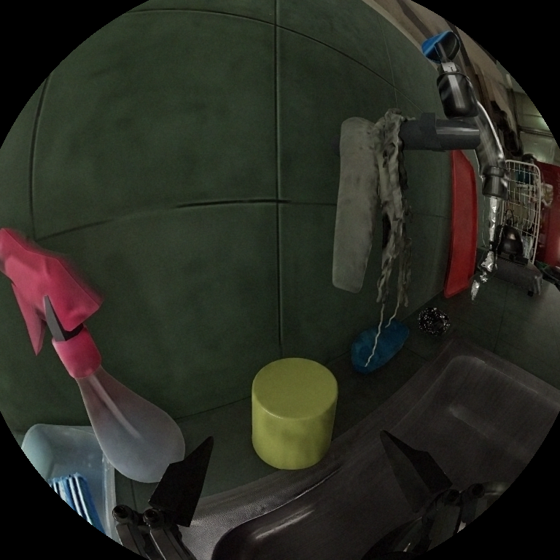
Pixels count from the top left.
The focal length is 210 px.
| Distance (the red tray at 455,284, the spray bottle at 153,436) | 73cm |
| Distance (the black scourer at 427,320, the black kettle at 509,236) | 73cm |
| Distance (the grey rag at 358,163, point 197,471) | 22cm |
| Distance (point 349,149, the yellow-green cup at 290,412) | 20cm |
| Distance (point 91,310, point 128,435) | 10cm |
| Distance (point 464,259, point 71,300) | 81cm |
